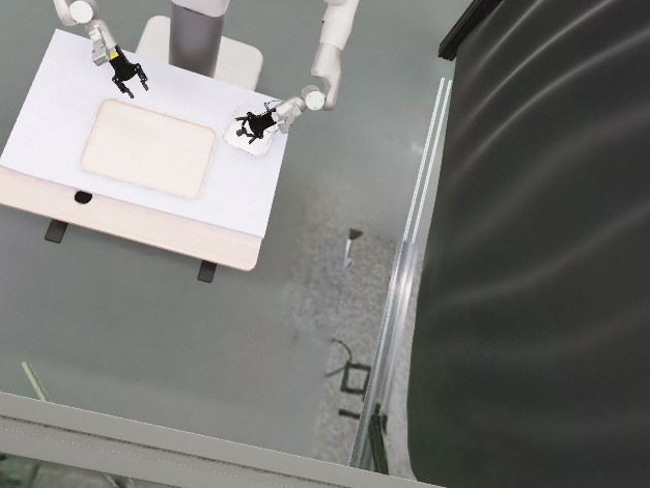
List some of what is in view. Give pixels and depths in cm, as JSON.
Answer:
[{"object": "beige rectangular tray", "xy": [176, 160], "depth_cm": 211.7}]

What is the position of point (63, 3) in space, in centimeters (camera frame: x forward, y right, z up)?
(182.2, -71.4, 66.0)

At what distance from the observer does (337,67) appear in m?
2.024

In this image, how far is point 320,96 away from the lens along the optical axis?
2.020 m

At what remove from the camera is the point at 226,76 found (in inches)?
104.00

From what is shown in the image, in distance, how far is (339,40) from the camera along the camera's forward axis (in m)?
2.008

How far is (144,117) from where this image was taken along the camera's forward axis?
6.985ft

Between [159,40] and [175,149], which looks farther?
[159,40]

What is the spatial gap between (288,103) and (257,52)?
0.775m

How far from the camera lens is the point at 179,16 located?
2031 millimetres

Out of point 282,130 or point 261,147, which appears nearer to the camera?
point 282,130

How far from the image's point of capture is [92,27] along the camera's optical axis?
1856mm

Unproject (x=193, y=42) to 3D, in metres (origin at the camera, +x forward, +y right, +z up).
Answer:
(2.135, -0.425, 0.652)

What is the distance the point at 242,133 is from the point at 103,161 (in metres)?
0.430

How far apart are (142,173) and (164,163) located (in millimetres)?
74

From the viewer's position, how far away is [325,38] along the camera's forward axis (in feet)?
6.593

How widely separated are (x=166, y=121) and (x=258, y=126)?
1.034ft
